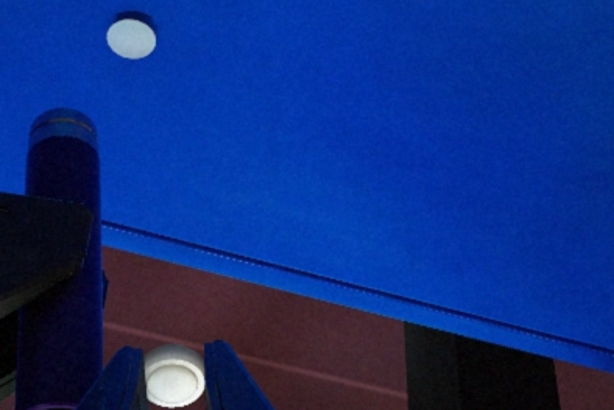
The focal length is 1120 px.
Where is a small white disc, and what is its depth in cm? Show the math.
Pixel: (122, 41)
Edges: (107, 38), (155, 38)
Size in the image = 155 − 107 = 48 px
Real size ≈ 1.2 cm
Depth = focal length × real size / size in the image = 1120 × 1.2 / 48 = 28.0 cm
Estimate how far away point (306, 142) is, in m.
0.299
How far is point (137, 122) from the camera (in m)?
0.298
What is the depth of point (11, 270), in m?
0.165
